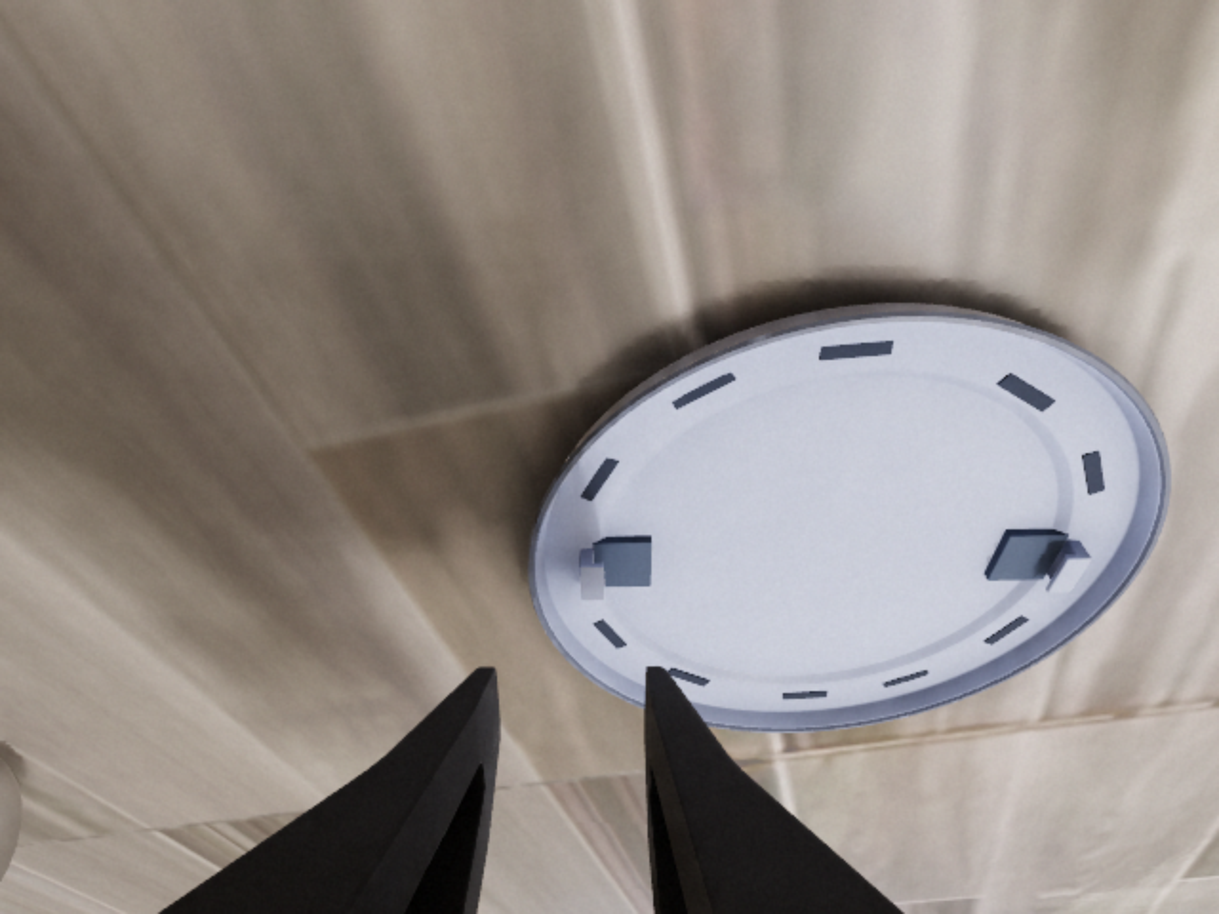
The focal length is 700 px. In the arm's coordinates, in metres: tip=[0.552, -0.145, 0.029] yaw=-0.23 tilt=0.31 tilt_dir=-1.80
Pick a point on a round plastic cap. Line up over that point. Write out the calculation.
Round plastic cap: pixel (991, 518)
Where the gripper would land: (577, 571)
Error right in the picture: about 0.076 m
Error up in the picture: about 0.013 m
Picture right, in the arm's axes = (cos(yaw), sin(yaw)) = (cos(-0.23), sin(-0.23)) = (0.974, -0.228)
Picture up, in the arm's axes = (-sin(yaw), cos(yaw)) = (0.228, 0.974)
Move = error right * picture right + error up * picture up = 0.076 * (0.974, -0.228) + 0.013 * (0.228, 0.974) = (0.077, -0.005) m
New position = tip + move = (0.552, -0.145) + (0.077, -0.005) = (0.629, -0.150) m
Length of the move = sqrt(0.077^2 + (-0.005)^2) = 0.077 m
Lined up to begin with (within 0.02 m)? 0.077 >= 0.02, so no
